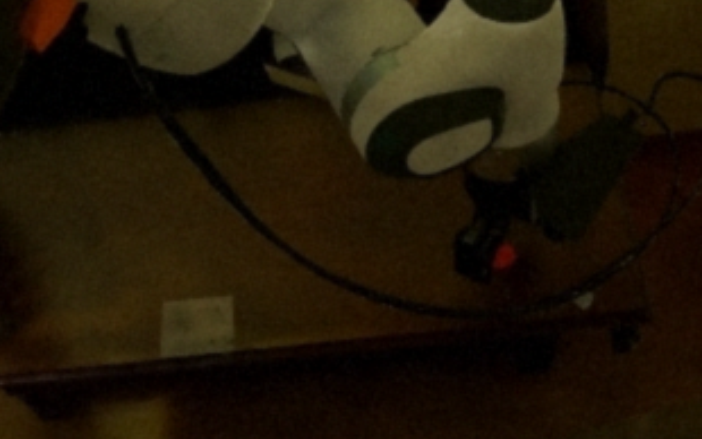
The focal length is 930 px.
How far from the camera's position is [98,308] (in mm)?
1012

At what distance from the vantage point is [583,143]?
2.639 ft

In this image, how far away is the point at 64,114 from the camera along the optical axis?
1172 mm

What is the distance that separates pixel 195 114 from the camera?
3.766ft

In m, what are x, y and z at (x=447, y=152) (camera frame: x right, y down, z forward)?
(0.072, -0.049, 0.702)

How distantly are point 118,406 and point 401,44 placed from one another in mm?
1329

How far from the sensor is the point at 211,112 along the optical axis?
114.7 cm

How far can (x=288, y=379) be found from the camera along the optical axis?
181.8 cm

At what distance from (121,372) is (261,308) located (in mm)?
163

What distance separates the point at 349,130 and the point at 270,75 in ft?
1.519

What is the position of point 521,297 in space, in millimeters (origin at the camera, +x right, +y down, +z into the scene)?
(177, 81, 964)

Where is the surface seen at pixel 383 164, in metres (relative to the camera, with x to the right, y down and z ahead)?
(0.024, -0.041, 0.700)

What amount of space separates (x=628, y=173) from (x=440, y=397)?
658 mm

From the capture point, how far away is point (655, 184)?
1.987 meters

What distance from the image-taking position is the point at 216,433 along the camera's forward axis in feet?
5.801

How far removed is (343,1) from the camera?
0.727 metres
